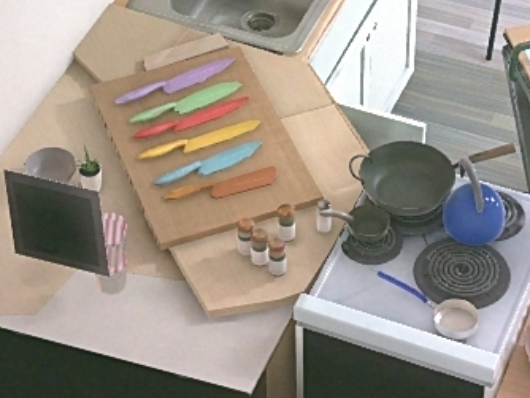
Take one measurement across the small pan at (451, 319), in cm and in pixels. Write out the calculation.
Real size ≈ 10.3 cm
Endpoints: (434, 319), (478, 319)
Size in pixels = 478 - 434 = 44 px
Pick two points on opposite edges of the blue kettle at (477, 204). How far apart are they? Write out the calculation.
Real size ≈ 14.0 cm
Endpoints: (449, 195), (504, 213)
Size in pixels = √((504 - 449)² + (213 - 195)²) = 58 px
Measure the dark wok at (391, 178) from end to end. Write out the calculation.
Real size ≈ 26.0 cm
Endpoints: (355, 178), (455, 178)
Size in pixels = 455 - 355 = 100 px
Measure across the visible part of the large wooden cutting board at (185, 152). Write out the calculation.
Real size ≈ 45.5 cm
Endpoints: (128, 178), (276, 112)
Size in pixels = √((276 - 128)² + (178 - 112)²) = 162 px
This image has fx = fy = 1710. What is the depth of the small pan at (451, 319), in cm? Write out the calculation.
Depth = focal length × real size / size in pixels = 1710 × 10.3 / 44 = 400.3 cm
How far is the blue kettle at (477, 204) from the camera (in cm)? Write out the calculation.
Depth = focal length × real size / size in pixels = 1710 × 14.0 / 58 = 412.8 cm
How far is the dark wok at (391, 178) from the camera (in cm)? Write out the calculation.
Depth = focal length × real size / size in pixels = 1710 × 26.0 / 100 = 444.6 cm
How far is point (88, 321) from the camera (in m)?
4.189
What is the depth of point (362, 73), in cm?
538.6
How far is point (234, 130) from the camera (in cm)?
458.1
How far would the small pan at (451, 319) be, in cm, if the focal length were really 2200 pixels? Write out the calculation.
Depth = focal length × real size / size in pixels = 2200 × 10.3 / 44 = 515.0 cm
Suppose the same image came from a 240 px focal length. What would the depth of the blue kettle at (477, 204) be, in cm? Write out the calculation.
Depth = focal length × real size / size in pixels = 240 × 14.0 / 58 = 57.9 cm
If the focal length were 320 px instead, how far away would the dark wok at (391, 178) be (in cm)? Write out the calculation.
Depth = focal length × real size / size in pixels = 320 × 26.0 / 100 = 83.2 cm
